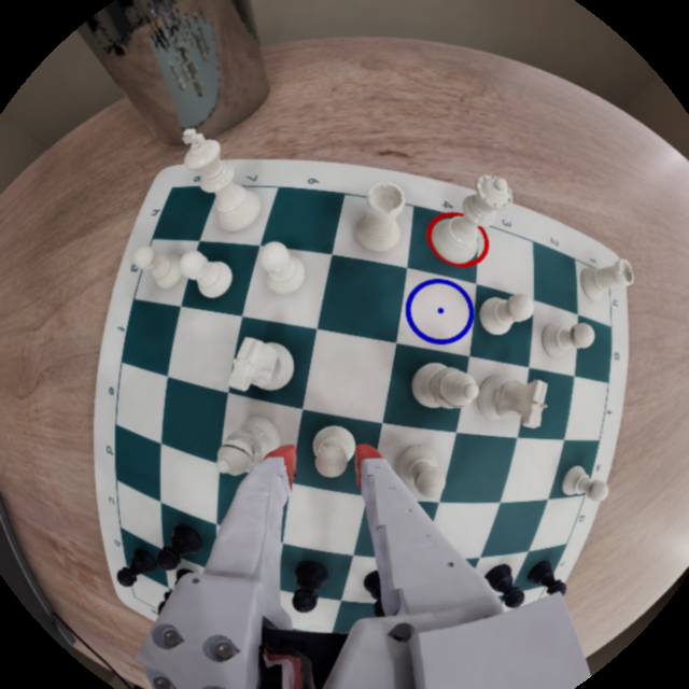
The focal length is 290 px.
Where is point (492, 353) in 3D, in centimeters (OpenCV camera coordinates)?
(7.6, 0.5, 13.3)

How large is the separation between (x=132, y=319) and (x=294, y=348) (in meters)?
0.102

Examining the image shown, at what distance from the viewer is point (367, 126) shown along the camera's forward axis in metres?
0.150

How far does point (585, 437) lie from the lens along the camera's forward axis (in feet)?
0.419

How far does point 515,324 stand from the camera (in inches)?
5.29

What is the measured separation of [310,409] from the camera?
0.131 m

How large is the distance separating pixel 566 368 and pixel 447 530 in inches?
4.50

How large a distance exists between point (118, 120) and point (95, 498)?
344 mm

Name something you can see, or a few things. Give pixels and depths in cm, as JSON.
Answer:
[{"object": "white rook", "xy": [377, 229], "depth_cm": 12.3}, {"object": "black pawn", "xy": [511, 594], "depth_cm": 9.4}, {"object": "white knight", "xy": [506, 401], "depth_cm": 11.3}, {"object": "white chess queen", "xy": [455, 248], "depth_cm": 12.9}, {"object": "white pawn", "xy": [334, 448], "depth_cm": 10.3}]

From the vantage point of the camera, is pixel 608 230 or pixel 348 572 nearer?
pixel 348 572

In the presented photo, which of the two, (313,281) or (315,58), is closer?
(313,281)

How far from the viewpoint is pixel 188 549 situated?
0.113m

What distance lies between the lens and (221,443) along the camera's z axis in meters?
0.129

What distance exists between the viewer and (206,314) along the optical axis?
13.5 centimetres

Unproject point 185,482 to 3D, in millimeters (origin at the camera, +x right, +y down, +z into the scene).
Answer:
(-87, 76, 127)

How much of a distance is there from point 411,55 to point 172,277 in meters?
0.280

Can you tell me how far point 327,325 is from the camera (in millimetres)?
134
